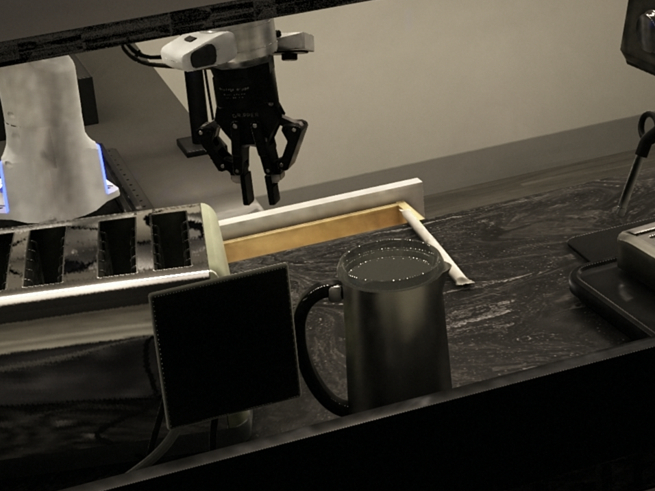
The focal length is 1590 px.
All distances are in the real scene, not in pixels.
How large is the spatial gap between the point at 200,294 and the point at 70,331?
0.25 meters

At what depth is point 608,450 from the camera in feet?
4.64

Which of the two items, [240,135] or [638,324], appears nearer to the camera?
[638,324]

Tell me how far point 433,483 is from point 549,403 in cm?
12.3

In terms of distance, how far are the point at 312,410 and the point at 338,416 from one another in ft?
0.10

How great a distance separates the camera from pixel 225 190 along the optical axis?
8.058ft

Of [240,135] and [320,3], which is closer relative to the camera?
[320,3]

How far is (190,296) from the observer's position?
121.8 cm

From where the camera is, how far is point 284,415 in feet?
5.08

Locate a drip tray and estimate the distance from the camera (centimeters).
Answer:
(634, 232), 170.1 centimeters

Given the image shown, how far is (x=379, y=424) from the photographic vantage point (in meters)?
1.32

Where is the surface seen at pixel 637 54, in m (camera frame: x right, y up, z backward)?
(0.310, 0.191, -1.585)

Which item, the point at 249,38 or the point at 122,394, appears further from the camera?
the point at 249,38

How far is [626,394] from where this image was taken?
1.40 m

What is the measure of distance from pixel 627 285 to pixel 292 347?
21.77 inches

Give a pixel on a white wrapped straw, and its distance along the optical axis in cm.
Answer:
[414,221], 193.7 cm

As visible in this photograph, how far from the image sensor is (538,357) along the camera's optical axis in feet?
5.29

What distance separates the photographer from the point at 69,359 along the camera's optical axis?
143.3cm

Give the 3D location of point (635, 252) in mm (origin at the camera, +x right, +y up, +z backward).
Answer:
(326, -7, -1679)
